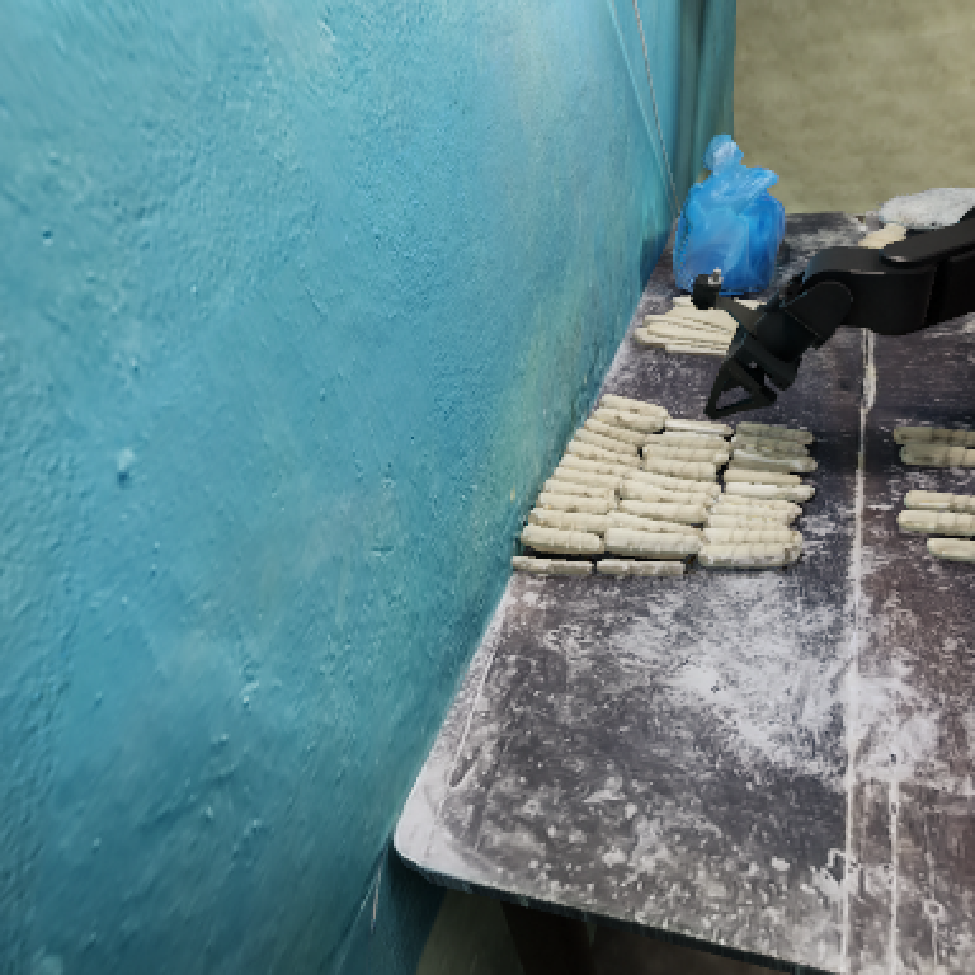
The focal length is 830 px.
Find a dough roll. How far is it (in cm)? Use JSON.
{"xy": [636, 542], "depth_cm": 84.3}
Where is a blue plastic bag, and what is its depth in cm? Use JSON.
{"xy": [750, 219], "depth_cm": 126.2}
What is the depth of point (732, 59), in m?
2.15
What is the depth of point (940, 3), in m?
1.97
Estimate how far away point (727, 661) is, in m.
0.74
